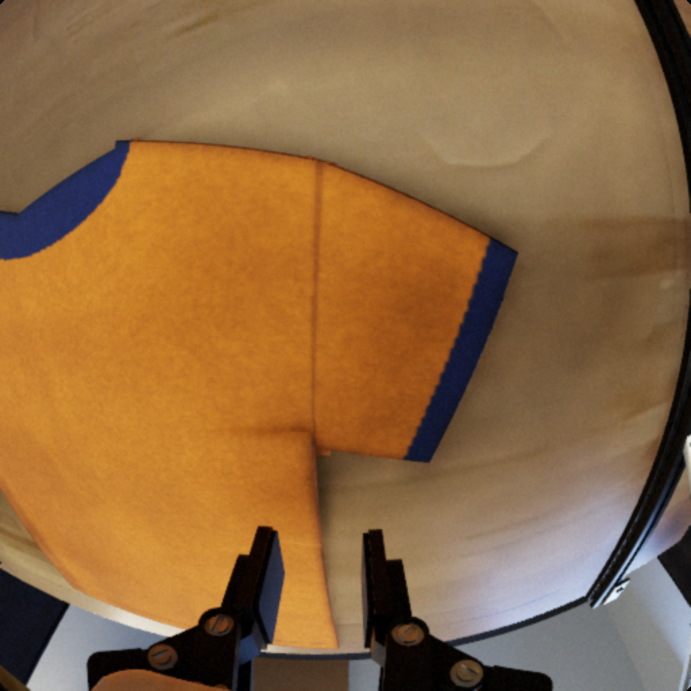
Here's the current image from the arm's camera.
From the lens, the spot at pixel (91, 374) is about 13 cm away.
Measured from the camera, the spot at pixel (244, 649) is 7 cm away.
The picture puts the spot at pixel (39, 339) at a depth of 13 cm.
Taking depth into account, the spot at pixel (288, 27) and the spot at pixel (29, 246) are 16 cm apart.
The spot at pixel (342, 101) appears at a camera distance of 10 cm.
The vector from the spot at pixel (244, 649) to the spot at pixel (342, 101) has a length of 19 cm.
